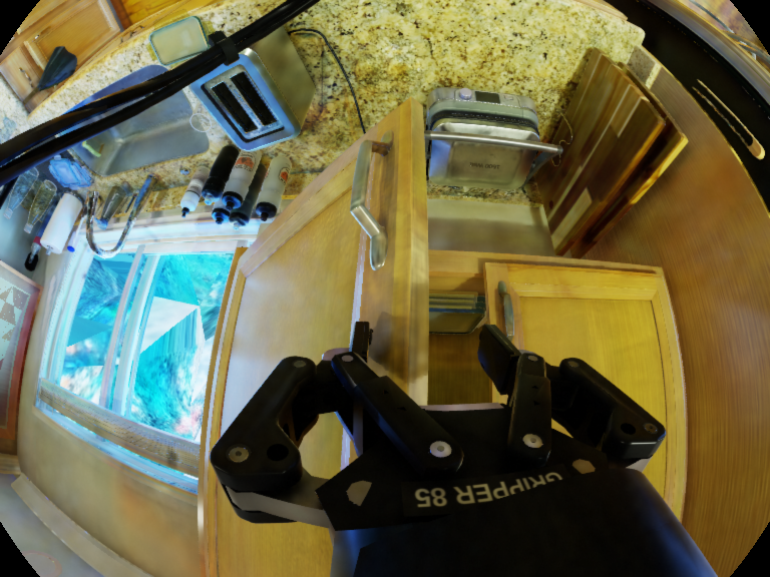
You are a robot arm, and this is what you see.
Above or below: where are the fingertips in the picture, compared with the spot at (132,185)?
below
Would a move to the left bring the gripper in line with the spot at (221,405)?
yes
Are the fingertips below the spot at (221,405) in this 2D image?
no
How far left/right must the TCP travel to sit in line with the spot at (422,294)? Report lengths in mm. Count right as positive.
-2
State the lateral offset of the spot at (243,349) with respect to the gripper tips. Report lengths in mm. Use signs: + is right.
-205
